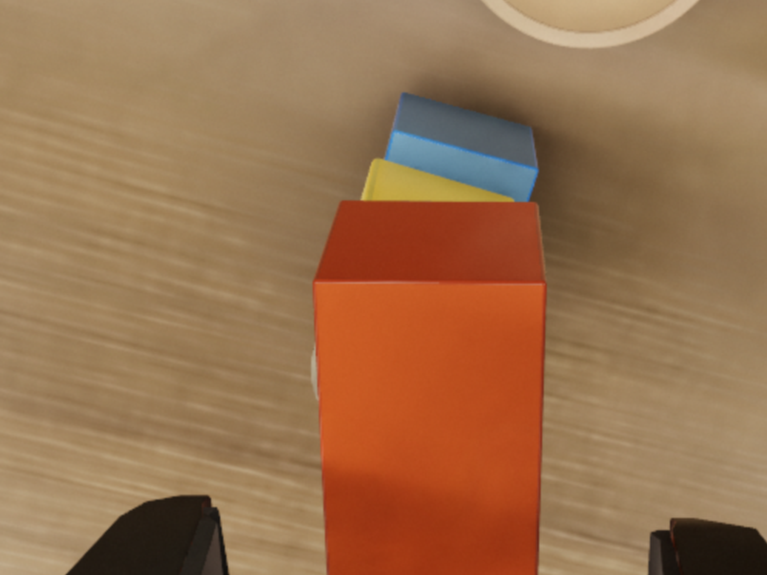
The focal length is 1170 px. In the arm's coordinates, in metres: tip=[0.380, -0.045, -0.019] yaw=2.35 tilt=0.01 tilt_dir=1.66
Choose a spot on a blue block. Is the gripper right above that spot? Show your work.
Blue block: pixel (444, 144)
Where the gripper would land: (442, 520)
Error right in the image ≈ -0.002 m
Error up in the image ≈ 0.025 m
Image right, in the arm's axes = (cos(yaw), sin(yaw)) = (cos(2.35), sin(2.35)) = (-0.703, 0.711)
Image up, in the arm's axes = (-sin(yaw), cos(yaw)) = (-0.711, -0.703)
Move = error right * image right + error up * image up = -0.002 * (-0.703, 0.711) + 0.025 * (-0.711, -0.703) = (-0.016, -0.019) m
Target = tip + move = (0.380, -0.045) + (-0.016, -0.019) = (0.364, -0.064) m
Length of the move = sqrt((-0.016)^2 + (-0.019)^2) = 0.025 m
Lined up (within 0.02 m)? 0.025 >= 0.02, so no
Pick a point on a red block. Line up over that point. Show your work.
Red block: pixel (448, 289)
Where the gripper would land: (442, 520)
Error right in the image ≈ 0.001 m
Error up in the image ≈ 0.034 m
Image right, in the arm's axes = (cos(yaw), sin(yaw)) = (cos(2.35), sin(2.35)) = (-0.703, 0.711)
Image up, in the arm's axes = (-sin(yaw), cos(yaw)) = (-0.711, -0.703)
Move = error right * image right + error up * image up = 0.001 * (-0.703, 0.711) + 0.034 * (-0.711, -0.703) = (-0.025, -0.023) m
Target = tip + move = (0.380, -0.045) + (-0.025, -0.023) = (0.355, -0.068) m
Length of the move = sqrt((-0.025)^2 + (-0.023)^2) = 0.034 m
Lined up before the move (within 0.02 m)? 0.034 >= 0.02, so no
